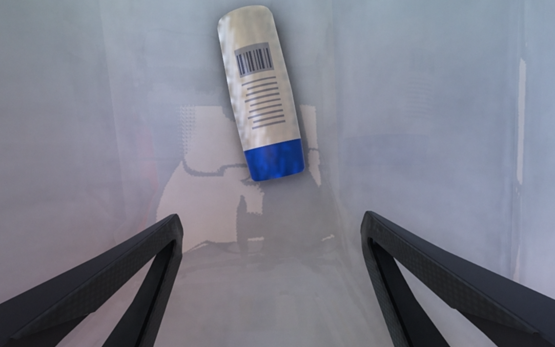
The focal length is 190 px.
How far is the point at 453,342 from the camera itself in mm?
115

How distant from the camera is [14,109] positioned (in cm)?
11.8

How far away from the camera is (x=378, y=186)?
0.157 m

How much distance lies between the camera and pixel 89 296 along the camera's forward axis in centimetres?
4.8

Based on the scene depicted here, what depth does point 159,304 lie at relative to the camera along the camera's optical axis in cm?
7.6

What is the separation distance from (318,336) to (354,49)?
9.12 inches

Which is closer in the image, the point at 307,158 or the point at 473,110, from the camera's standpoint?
the point at 473,110

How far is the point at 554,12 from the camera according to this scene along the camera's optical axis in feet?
0.247

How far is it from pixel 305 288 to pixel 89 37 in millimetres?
290

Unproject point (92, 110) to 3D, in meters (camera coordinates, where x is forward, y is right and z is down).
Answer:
(0.155, -0.161, -0.055)

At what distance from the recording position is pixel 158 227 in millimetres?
79

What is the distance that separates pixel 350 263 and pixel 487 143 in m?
0.133

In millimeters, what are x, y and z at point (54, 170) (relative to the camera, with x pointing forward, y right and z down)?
(137, -171, -3)

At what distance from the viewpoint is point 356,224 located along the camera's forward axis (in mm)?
182

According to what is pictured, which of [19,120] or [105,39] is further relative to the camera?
[105,39]

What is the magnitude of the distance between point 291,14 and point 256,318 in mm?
282

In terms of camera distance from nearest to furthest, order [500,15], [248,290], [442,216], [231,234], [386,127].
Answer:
1. [500,15]
2. [442,216]
3. [386,127]
4. [248,290]
5. [231,234]

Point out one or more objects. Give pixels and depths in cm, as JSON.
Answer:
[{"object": "white bottle", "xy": [254, 62], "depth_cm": 16.0}]
